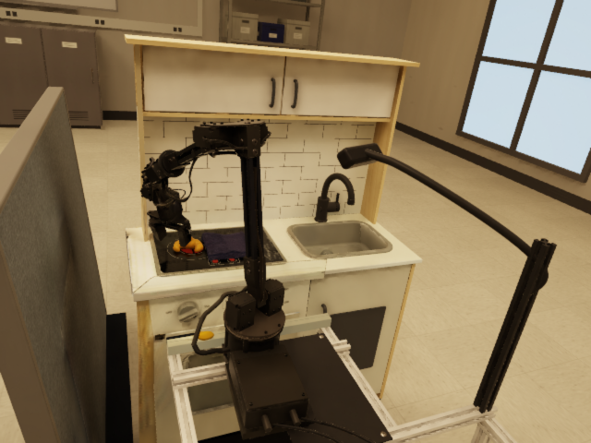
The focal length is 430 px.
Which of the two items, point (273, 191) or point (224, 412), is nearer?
point (224, 412)

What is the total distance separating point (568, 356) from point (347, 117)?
1.537m

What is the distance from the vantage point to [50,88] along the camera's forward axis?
1.339 m

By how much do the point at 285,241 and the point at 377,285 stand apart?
0.242 meters

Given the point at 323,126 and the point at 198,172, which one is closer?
the point at 198,172

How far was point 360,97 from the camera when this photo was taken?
1.030 m

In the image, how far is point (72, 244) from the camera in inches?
44.87

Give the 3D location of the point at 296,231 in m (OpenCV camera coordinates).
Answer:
(0.004, 0.025, 1.127)

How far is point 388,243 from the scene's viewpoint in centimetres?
108.4

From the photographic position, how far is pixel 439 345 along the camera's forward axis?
1811mm

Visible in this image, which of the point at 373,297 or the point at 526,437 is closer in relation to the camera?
the point at 373,297

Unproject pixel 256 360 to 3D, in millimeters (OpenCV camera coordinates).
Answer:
(-59, 209, 650)

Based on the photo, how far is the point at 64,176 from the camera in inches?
45.48

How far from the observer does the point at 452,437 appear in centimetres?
140.0

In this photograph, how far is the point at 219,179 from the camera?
105.5cm

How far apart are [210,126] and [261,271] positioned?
0.222 meters

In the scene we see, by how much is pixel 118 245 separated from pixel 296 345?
1802mm

